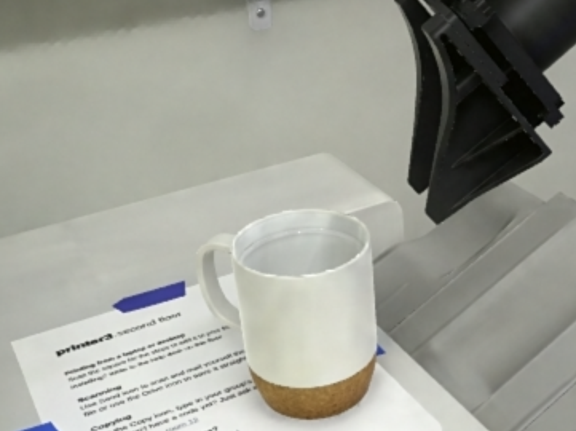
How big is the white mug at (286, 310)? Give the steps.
Actual span ≈ 13.4 cm
Opposite edges: (281, 212), (293, 417)
Apparent span = √((293 - 281)² + (417 - 212)²) = 205 px
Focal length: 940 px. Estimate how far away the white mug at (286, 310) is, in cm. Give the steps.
Depth = focal length · actual span / apparent span = 940 · 13.4 / 205 = 61.4 cm
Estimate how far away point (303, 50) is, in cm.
116.4
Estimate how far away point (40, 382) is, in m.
0.661
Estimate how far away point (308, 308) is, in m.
0.568
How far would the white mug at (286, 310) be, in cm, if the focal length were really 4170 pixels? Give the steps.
Depth = focal length · actual span / apparent span = 4170 · 13.4 / 205 = 272.6 cm
